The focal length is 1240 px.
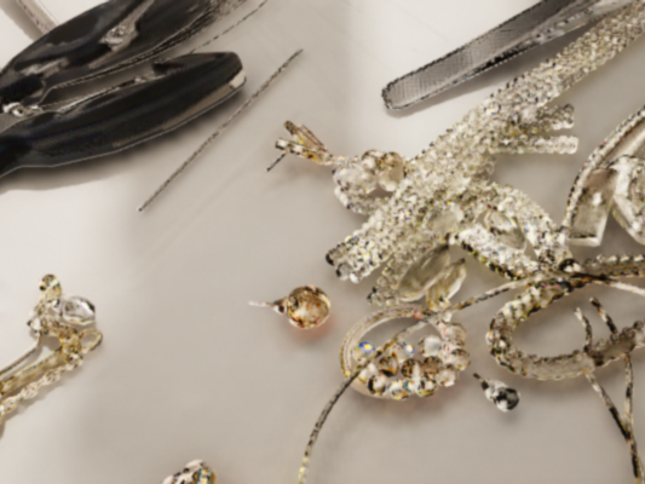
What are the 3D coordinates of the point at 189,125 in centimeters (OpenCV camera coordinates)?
(-3.2, -2.8, 29.5)

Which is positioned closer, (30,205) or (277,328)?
(277,328)

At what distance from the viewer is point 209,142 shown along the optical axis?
0.286 metres

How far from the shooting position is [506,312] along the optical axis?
0.221m

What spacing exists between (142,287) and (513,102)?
88 mm

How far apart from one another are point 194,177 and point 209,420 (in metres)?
0.071

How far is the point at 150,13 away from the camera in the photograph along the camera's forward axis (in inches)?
12.34

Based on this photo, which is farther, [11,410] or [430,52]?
[430,52]

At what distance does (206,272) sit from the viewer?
0.843ft

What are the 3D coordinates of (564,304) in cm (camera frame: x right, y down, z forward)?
(4.4, 1.1, 22.6)

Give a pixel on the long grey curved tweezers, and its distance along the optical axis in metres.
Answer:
[512,33], 0.276 metres

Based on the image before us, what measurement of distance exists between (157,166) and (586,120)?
0.320ft

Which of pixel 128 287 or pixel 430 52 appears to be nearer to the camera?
pixel 128 287

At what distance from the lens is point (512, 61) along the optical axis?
0.916 feet

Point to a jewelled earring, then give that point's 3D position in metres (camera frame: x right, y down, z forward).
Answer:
(351,191), at (0.006, -0.010, 0.258)

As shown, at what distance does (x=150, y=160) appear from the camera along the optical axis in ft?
0.949

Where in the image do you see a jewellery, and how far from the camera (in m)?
[639, 472], 0.194 m

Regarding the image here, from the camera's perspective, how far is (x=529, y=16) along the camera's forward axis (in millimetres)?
277

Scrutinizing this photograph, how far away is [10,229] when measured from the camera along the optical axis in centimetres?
28.5

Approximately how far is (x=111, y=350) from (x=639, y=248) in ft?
0.343

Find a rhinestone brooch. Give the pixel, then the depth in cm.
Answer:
(504, 258), 23.1 cm
